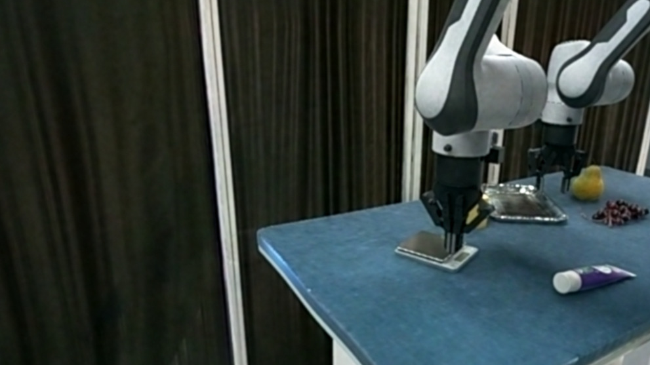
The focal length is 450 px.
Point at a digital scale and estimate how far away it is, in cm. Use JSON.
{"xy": [431, 253], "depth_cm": 80.7}
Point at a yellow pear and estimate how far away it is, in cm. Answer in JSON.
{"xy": [584, 191], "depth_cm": 116.3}
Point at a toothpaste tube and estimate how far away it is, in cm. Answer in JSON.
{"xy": [599, 273], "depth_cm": 73.8}
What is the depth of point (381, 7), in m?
1.055
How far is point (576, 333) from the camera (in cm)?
61.9
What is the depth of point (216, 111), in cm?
88.1
